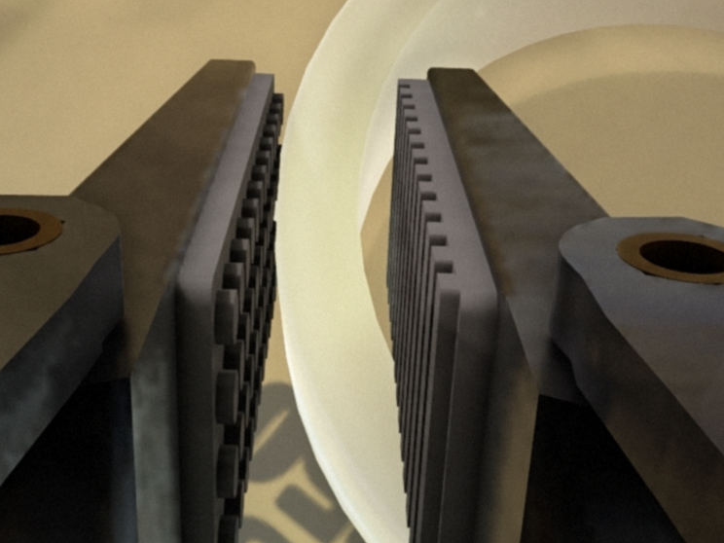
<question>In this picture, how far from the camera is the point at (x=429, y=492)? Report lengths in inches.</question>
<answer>2.4 inches.</answer>
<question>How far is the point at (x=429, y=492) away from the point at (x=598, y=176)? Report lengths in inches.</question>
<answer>3.5 inches.</answer>
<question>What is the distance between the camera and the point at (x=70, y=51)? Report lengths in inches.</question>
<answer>5.6 inches.</answer>
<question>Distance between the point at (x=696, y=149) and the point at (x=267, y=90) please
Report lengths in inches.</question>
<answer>2.8 inches.</answer>
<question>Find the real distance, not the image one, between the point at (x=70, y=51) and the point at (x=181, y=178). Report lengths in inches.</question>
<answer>3.3 inches.</answer>
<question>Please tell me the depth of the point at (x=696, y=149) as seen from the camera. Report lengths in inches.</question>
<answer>5.6 inches.</answer>
